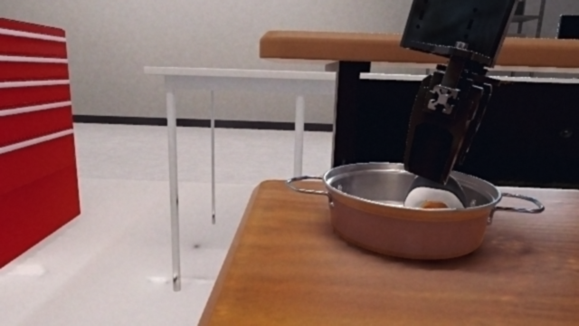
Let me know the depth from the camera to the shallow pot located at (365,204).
Approximately 8.2 inches.
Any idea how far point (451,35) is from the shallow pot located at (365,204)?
Approximately 3.8 inches.
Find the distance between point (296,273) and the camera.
Approximately 7.7 inches.
